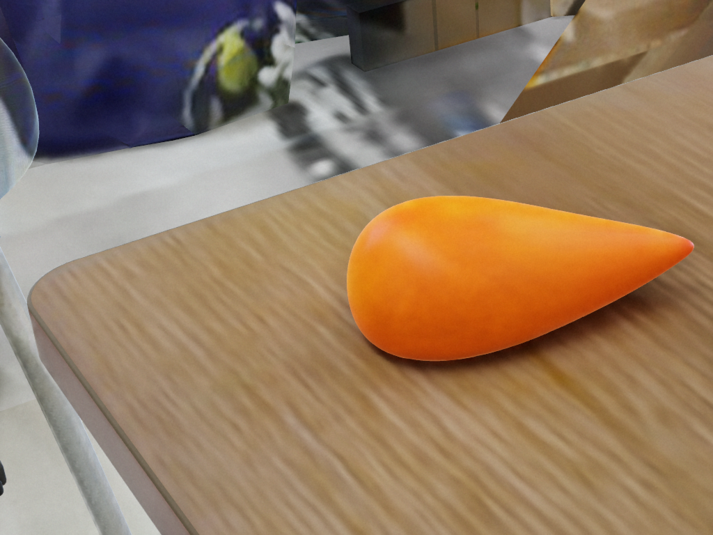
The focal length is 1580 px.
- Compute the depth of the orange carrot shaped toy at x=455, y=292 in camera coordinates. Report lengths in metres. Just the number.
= 0.327
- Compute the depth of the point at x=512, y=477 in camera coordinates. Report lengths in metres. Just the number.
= 0.301
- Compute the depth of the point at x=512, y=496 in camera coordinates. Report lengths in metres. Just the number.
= 0.296
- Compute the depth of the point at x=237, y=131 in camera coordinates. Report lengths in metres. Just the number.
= 2.106
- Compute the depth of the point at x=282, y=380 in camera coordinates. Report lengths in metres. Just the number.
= 0.336
